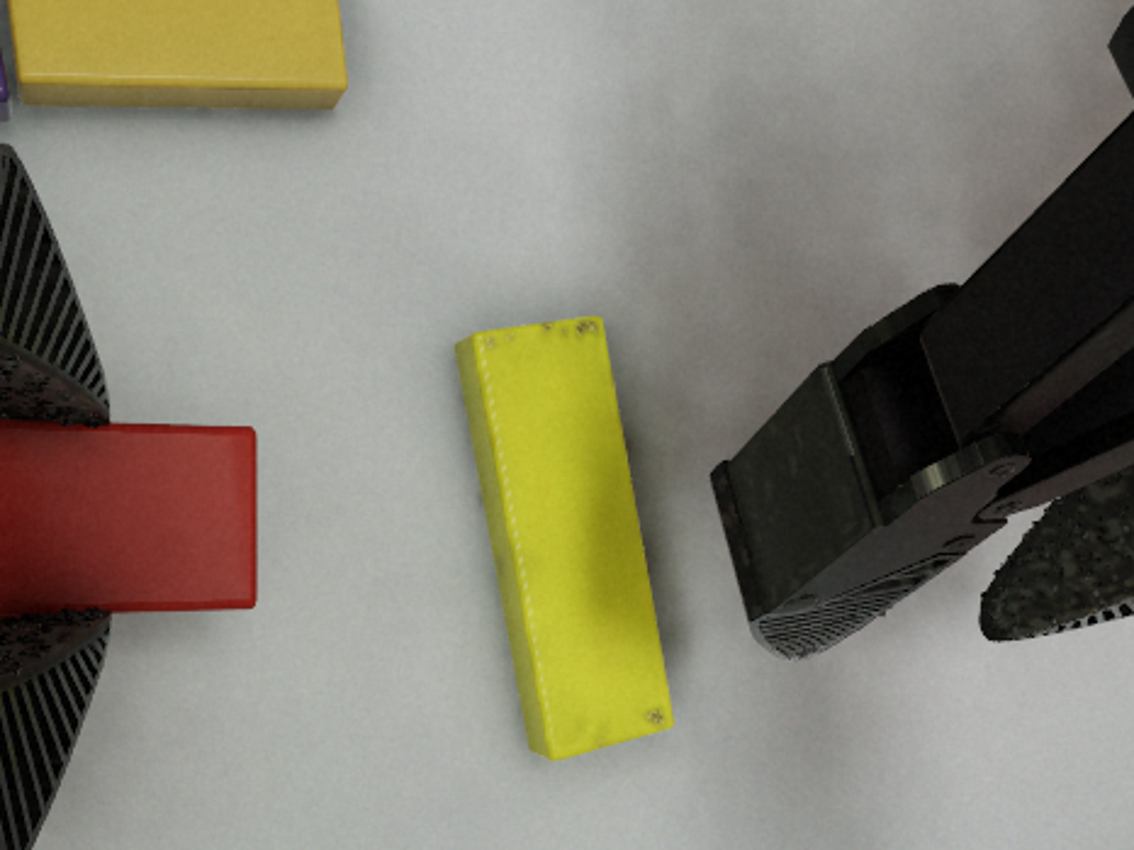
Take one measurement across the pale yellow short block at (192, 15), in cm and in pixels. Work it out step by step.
Physical size ≈ 6.0 cm
Endpoints: (7, 13), (340, 17)
Size in pixels = sqrt((340 - 7)^2 + (17 - 13)^2) = 333 px
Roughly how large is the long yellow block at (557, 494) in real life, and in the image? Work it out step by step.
Physical size ≈ 9.1 cm
Endpoints: (526, 324), (603, 747)
Size in pixels = sqrt((603 - 526)^2 + (747 - 324)^2) = 430 px
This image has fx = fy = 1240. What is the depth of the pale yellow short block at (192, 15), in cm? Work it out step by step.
Distance = focal length * physical size / size in pixels = 1240 * 6.0 / 333 = 22.3 cm
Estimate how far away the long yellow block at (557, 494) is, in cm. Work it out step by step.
Distance = focal length * physical size / size in pixels = 1240 * 9.1 / 430 = 26.2 cm
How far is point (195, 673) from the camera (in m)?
0.248
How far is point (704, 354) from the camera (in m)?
0.293
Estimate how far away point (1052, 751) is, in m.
0.333
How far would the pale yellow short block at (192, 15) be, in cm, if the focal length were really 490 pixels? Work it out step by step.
Distance = focal length * physical size / size in pixels = 490 * 6.0 / 333 = 8.8 cm
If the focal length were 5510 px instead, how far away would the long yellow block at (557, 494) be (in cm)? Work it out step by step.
Distance = focal length * physical size / size in pixels = 5510 * 9.1 / 430 = 116.6 cm
